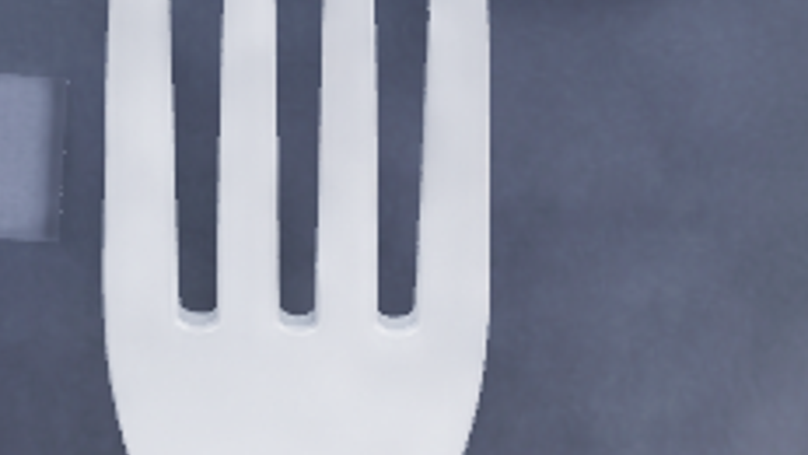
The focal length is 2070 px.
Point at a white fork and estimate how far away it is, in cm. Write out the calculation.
Location: (369, 439)
Edges: (108, 371), (482, 371)
Size in pixels = 482 − 108 = 374 px
Physical size ≈ 2.6 cm
Distance = focal length × physical size / size in pixels = 2070 × 2.6 / 374 = 14.4 cm
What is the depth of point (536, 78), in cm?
24.3
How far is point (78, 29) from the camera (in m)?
0.24
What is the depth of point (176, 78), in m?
0.24
